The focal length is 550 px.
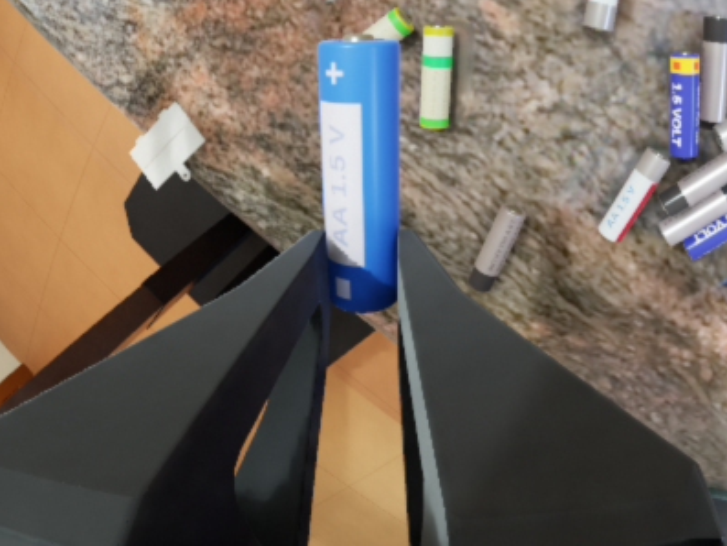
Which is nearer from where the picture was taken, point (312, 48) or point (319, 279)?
point (319, 279)

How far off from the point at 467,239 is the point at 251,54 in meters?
0.156

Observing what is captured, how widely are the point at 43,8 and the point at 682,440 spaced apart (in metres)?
0.532

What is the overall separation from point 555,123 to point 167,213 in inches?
41.88

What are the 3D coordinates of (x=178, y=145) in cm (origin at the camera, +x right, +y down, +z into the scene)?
(-11.6, -7.6, 31.8)

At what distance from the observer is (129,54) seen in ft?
0.989

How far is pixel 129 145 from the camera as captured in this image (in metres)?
1.432

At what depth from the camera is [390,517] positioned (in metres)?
1.878

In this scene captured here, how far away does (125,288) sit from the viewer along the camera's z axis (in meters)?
1.720

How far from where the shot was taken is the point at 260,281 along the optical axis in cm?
7.3

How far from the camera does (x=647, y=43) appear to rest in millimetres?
213

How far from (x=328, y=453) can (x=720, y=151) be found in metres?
1.726

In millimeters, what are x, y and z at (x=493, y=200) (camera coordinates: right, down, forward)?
(68, -37, 276)

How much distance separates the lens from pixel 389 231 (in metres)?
0.097

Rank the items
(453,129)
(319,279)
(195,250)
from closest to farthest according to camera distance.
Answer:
(319,279) → (453,129) → (195,250)

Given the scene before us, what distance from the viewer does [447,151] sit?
0.889 feet

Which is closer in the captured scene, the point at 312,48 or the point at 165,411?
the point at 165,411
